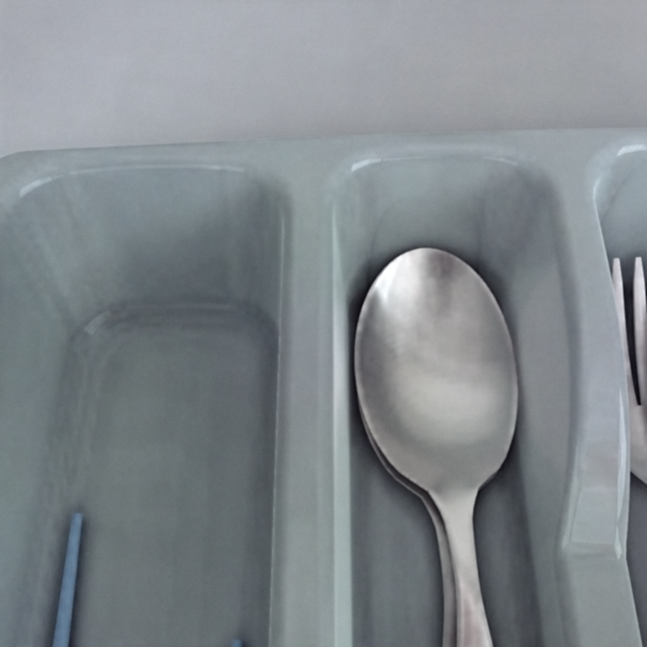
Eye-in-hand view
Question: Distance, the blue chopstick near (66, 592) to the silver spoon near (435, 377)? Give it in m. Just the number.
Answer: 0.112

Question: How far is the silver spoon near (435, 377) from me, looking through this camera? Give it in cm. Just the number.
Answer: 21.0

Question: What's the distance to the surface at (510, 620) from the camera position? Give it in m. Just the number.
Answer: 0.186

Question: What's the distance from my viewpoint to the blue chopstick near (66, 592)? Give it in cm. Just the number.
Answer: 19.0

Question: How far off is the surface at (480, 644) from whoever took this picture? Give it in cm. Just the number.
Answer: 16.4

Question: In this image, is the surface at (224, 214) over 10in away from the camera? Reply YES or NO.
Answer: NO

